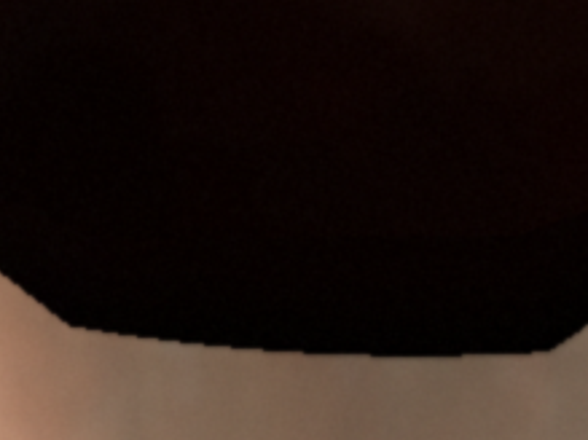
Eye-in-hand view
Prompt: Estimate depth: pixel (363, 304). (in m)
Response: ~0.019 m

Prompt: Q: distance between pixel (363, 304) and pixel (76, 224) (m)?
Response: ~0.004 m

Prompt: what is distance of pixel (251, 218) to the camera
(in m)
Response: ~0.018 m

Prompt: Estimate the camera's range to pixel (154, 296). (in m)
Response: ~0.019 m

Prompt: Pixel (76, 224) — depth (m)?
Response: ~0.019 m

Prompt: Depth estimate for pixel (404, 393), please. (in m)
Response: ~0.018 m

